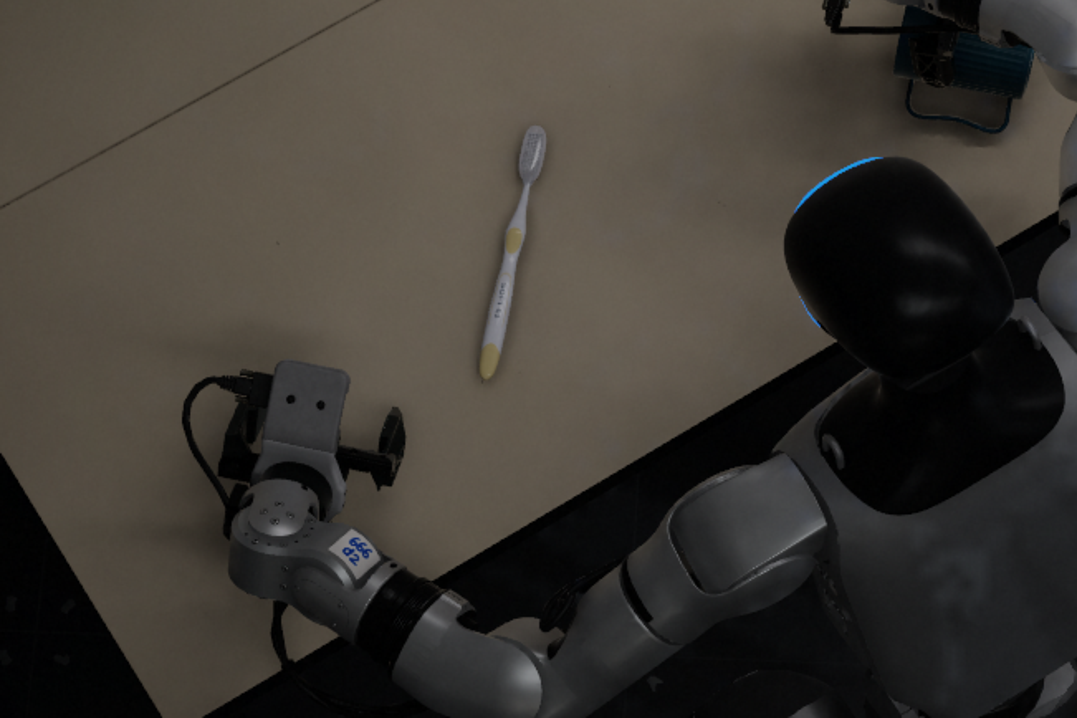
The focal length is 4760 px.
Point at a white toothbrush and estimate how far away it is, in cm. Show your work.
Location: (510, 258)
Endpoints: (487, 380), (538, 126)
Size in the image = √((538 - 487)² + (380 - 126)²) = 259 px
Physical size ≈ 18.9 cm
Depth = focal length · physical size / size in the image = 4760 · 18.9 / 259 = 347.4 cm
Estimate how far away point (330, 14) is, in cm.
339.0
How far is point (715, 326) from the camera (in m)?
3.29
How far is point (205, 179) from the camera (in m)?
3.33
